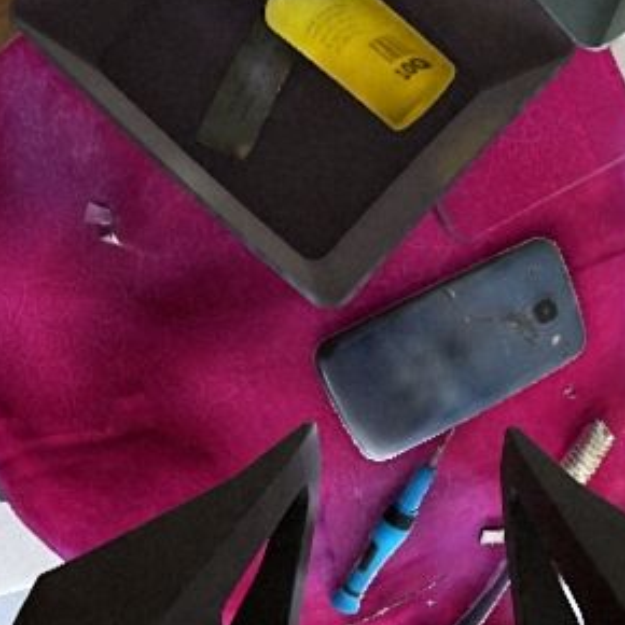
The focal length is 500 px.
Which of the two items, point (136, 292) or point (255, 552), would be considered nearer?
point (255, 552)

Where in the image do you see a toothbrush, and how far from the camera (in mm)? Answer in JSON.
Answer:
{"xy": [496, 587], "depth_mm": 246}

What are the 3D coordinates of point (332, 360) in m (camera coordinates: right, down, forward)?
(0.009, 0.021, 0.214)

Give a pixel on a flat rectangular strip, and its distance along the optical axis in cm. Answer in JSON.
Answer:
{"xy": [242, 113], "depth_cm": 19.1}

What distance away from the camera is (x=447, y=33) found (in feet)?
0.60

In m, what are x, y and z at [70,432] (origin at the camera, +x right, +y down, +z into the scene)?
(-0.122, 0.058, 0.227)

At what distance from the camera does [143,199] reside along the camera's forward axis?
0.672 feet

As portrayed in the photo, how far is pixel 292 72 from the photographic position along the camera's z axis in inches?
7.59

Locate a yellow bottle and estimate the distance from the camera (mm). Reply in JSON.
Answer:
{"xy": [343, 48], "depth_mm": 159}

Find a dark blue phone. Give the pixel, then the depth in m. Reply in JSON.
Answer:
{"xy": [505, 322], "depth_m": 0.214}

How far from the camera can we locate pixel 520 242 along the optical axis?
8.48 inches

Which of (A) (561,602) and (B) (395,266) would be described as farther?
(B) (395,266)

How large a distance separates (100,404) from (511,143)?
22.6cm

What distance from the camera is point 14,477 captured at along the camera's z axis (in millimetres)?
231

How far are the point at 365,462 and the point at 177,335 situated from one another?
0.347 ft

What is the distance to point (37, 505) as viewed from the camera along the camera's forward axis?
0.770 feet

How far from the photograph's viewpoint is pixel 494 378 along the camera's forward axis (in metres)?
0.22

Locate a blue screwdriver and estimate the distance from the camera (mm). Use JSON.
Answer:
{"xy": [389, 526], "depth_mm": 227}

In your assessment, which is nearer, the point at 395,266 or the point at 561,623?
the point at 561,623

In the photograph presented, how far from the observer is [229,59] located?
191mm

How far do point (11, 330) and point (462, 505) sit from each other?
0.24m

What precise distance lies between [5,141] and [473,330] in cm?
23.3
